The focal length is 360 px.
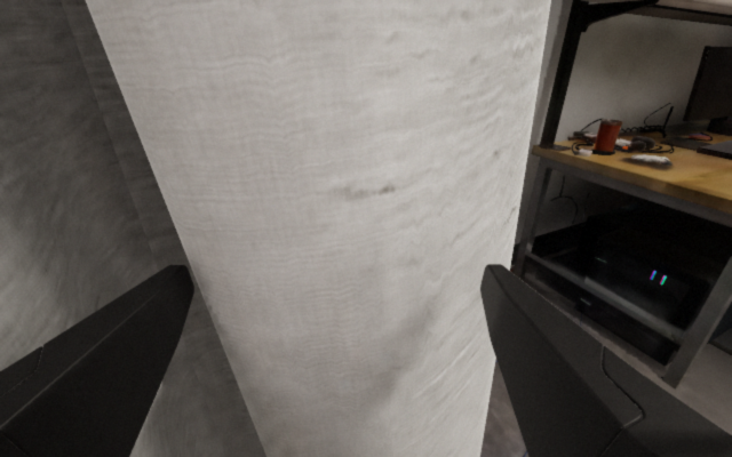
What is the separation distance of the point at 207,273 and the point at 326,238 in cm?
3.4

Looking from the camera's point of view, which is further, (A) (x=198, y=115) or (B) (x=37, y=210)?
(B) (x=37, y=210)

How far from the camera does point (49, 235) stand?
118 mm

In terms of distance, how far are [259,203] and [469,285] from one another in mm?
80

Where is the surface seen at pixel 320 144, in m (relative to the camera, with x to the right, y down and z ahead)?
(-0.009, -0.017, 0.073)

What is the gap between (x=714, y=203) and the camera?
4.013 ft

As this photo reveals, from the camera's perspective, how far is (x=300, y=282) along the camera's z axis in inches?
3.55

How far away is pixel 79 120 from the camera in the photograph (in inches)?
6.06

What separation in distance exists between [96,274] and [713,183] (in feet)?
6.036

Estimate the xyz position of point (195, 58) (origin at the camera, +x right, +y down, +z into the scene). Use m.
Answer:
(-0.031, -0.031, 0.064)

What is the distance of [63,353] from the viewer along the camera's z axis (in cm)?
6.8

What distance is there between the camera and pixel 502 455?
118.7cm

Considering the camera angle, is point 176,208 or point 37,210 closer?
point 176,208

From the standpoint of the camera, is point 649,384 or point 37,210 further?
point 37,210

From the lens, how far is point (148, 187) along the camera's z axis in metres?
0.159

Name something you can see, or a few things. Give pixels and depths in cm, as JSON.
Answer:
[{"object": "reddish-orange cup", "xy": [612, 133], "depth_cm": 160.4}]

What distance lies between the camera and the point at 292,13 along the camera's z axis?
0.202 feet

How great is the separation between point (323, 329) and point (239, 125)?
57 millimetres
